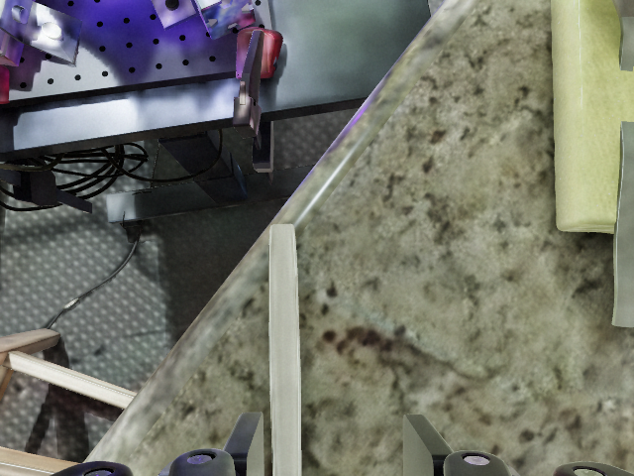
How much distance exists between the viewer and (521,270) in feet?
0.60

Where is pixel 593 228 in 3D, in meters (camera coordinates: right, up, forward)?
(0.110, 0.004, 0.176)

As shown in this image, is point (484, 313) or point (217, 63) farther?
point (217, 63)

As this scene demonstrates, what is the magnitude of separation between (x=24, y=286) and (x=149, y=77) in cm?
96.4

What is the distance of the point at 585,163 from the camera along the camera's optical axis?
0.17 metres

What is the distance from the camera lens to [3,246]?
1.14m

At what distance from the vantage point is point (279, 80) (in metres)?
0.43

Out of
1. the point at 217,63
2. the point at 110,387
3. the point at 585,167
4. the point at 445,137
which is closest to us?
the point at 585,167

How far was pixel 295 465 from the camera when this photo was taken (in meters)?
0.17

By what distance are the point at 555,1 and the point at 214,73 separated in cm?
30.7

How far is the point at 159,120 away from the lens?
42.5cm

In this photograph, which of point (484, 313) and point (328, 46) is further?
point (328, 46)

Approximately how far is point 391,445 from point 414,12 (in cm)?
41.6

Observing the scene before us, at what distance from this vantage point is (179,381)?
17.5cm

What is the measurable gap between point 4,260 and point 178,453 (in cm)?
122.3

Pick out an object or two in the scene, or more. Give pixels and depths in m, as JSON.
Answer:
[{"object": "wooden chair", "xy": [28, 345], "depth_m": 0.949}]

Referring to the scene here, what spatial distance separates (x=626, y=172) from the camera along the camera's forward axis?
6.56 inches

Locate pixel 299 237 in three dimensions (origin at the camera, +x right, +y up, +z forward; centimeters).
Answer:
(-0.7, 0.0, 18.3)
